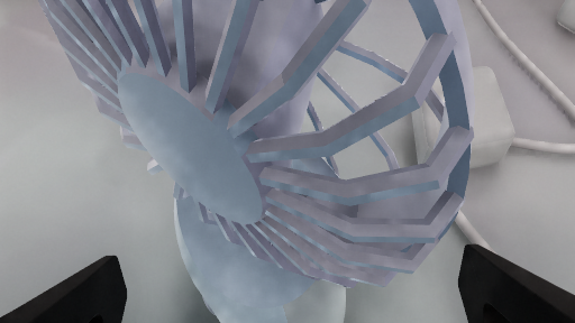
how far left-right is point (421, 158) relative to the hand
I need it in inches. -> 2.0 in to the right.
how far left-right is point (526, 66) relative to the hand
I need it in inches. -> 4.5 in to the right.
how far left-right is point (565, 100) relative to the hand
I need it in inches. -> 4.8 in to the right.
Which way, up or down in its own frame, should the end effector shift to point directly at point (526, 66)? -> Up.
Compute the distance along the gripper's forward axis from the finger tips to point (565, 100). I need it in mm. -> 95 mm.
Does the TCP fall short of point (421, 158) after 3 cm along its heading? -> Yes.
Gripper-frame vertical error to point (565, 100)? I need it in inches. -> 0.4 in up.
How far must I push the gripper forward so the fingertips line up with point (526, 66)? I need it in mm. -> 120 mm.
